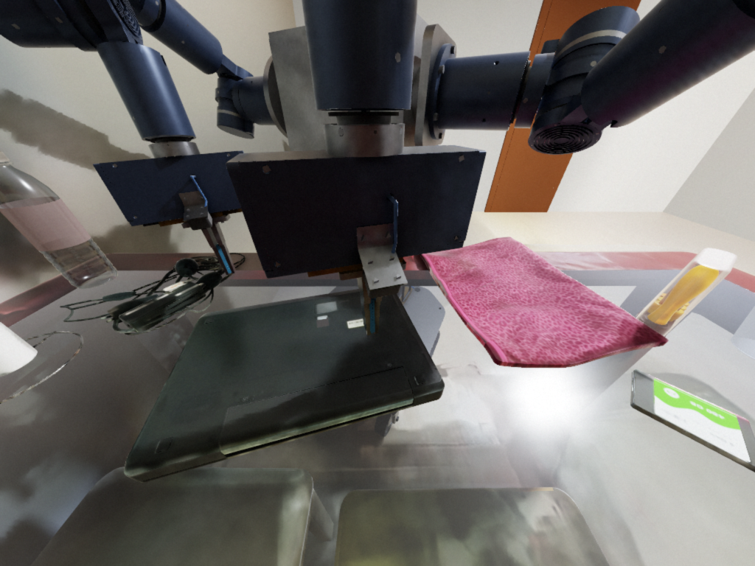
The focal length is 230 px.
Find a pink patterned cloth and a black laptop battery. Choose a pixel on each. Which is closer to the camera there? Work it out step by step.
Pink patterned cloth: pixel (487, 284), depth ≈ 48.2 cm
Black laptop battery: pixel (313, 405), depth ≈ 25.7 cm
Comparison: 25.7 < 48.2
Closer to the camera: black laptop battery
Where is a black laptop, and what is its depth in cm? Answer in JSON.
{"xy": [312, 351], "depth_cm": 31.7}
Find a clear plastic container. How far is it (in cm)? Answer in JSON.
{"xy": [669, 314], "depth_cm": 33.8}
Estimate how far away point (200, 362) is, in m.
0.302
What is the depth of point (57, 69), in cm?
53.7
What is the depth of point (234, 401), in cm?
26.1
